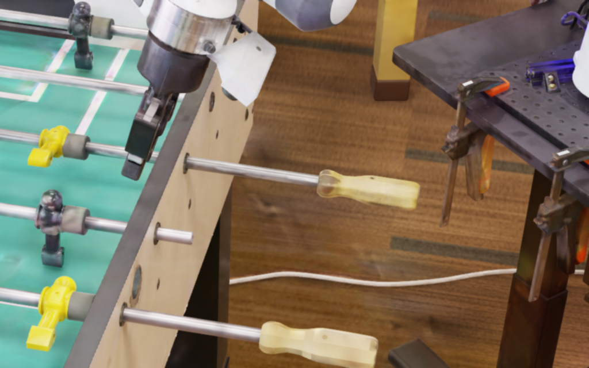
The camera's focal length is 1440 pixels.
sensor-to-spot at pixel [567, 209] distance - 2.01 m
shallower of the goalie rod located at [104, 25] and the spot at pixel [408, 348] - the goalie rod located at [104, 25]
additional distance the spot at pixel [390, 282] beyond the spot at pixel [115, 268] - 1.33 m
dist the spot at pixel [567, 209] to the goalie rod located at [104, 25] - 0.71 m
the spot at pixel [555, 254] or the spot at pixel [432, 176] farther away - the spot at pixel [432, 176]
the spot at pixel [226, 300] depth from viewpoint - 2.53 m
distance between the spot at pixel [555, 254] and the spot at pixel [226, 300] - 0.64 m
